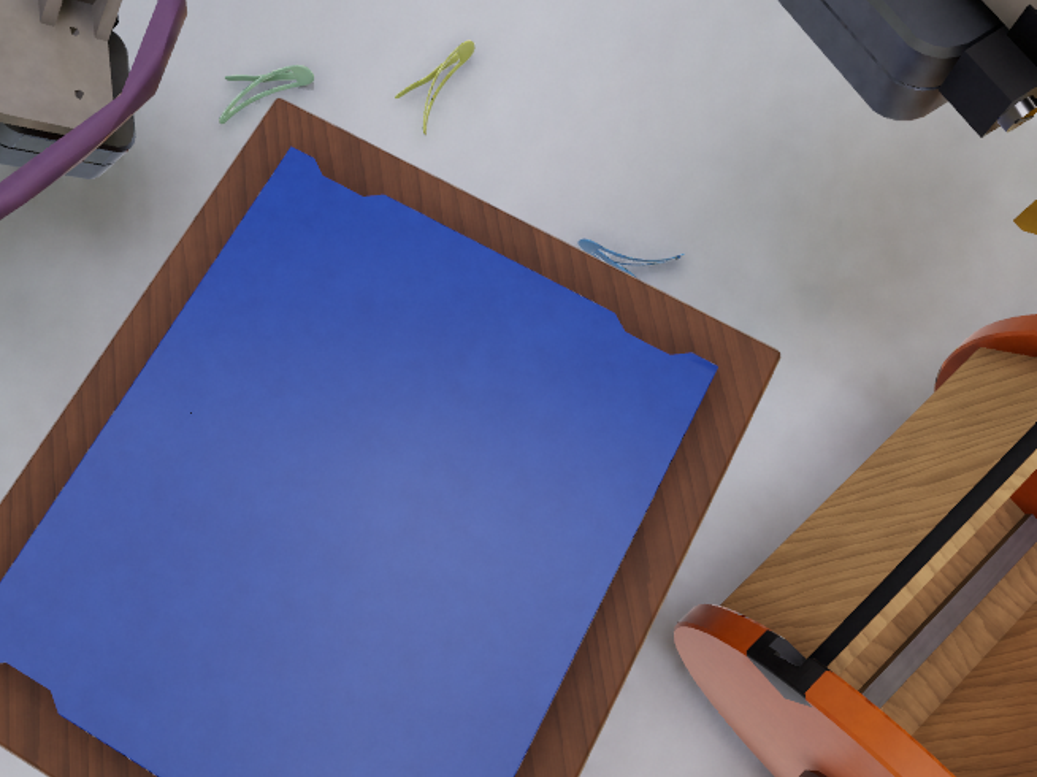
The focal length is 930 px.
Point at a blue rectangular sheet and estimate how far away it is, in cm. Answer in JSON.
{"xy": [433, 482], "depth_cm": 19.7}
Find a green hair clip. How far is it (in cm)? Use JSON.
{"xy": [303, 78], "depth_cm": 40.0}
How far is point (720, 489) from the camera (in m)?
0.361
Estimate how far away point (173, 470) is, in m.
0.197
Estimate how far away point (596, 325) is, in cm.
20.6
